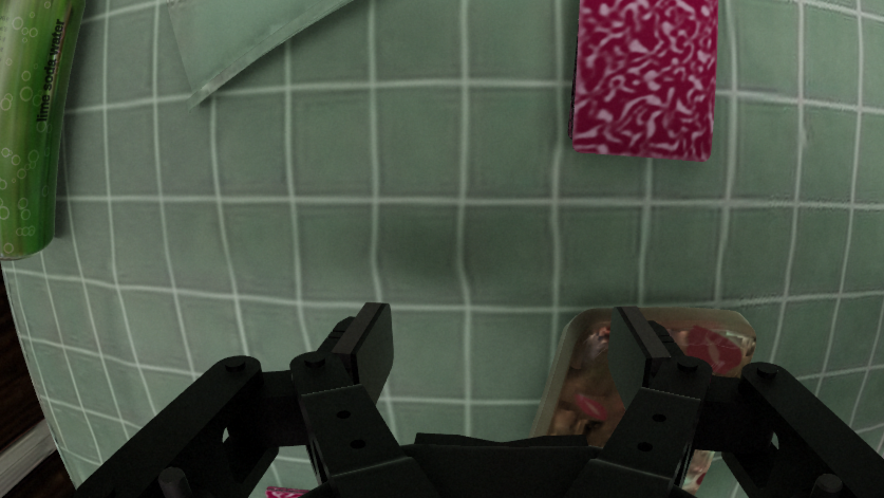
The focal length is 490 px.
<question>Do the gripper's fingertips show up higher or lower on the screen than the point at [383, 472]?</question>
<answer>higher</answer>
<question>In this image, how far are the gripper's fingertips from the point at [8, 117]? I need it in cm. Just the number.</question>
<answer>24.2</answer>
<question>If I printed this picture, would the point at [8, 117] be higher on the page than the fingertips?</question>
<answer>yes</answer>
